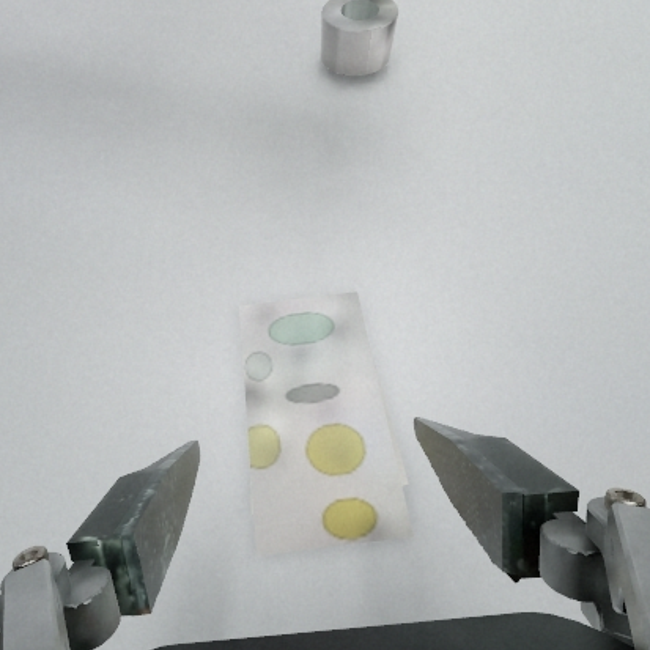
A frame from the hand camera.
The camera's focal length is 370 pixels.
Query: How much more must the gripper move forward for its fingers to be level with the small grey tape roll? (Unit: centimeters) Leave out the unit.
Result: 20.9
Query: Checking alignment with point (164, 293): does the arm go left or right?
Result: left
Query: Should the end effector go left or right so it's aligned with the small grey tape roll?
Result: right
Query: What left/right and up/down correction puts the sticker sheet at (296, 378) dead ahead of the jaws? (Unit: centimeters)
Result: left: 0.0 / up: 0.5
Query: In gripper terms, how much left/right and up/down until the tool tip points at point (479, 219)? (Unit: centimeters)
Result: right: 12.6 / up: 9.8
